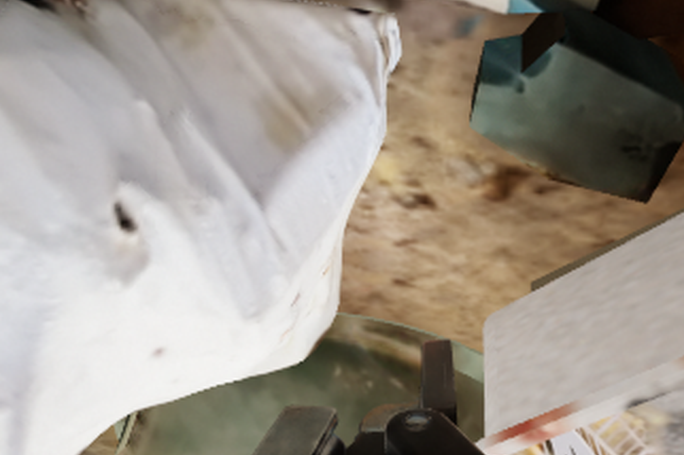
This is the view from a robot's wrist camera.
### Tell me the distance from the viewpoint to the small dark green block seen at (561, 122). I need it in metres. Reply in plain English.
From the lens, the small dark green block seen at (561, 122) is about 0.439 metres away.

### What's the actual width of the small dark green block seen at (561, 122) in metres? Reply in plain English.
The width of the small dark green block seen at (561, 122) is about 0.142 metres.

